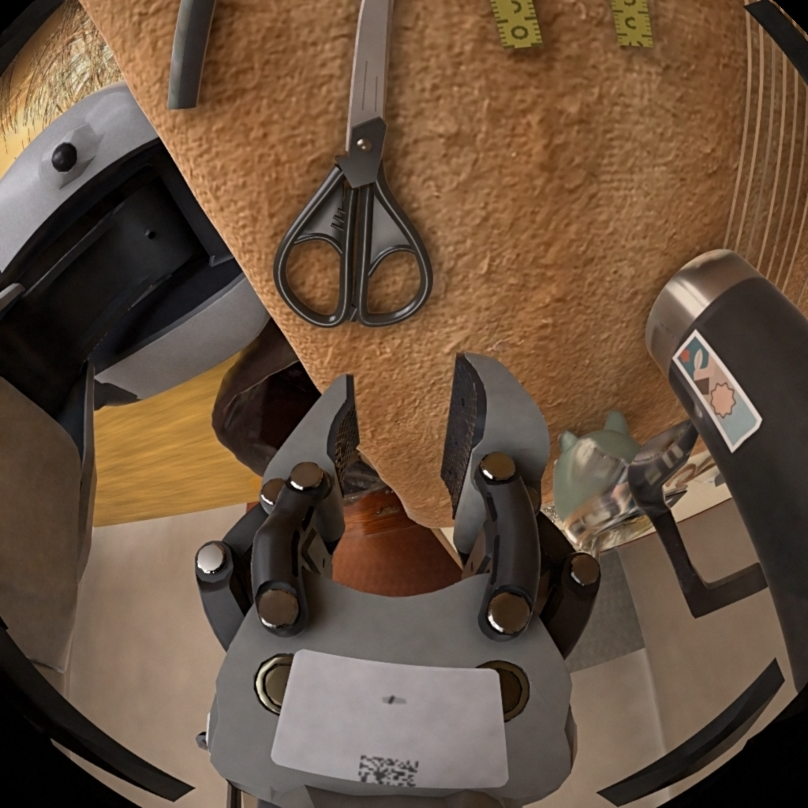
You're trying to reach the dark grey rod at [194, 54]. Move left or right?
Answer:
Should be left.
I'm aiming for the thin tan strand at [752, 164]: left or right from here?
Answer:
Right, judging by the image.
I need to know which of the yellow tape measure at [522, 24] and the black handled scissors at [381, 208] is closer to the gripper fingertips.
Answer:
The black handled scissors — that one's closer.
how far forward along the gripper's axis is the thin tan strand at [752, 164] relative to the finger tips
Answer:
Estimated 7.3 centimeters.
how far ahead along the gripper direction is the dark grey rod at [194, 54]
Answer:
That'd be 3.2 centimeters.
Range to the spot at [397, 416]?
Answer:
The camera is 23.7 centimeters from the spot at [397, 416].
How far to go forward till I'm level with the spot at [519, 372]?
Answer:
Something like 6.4 centimeters.
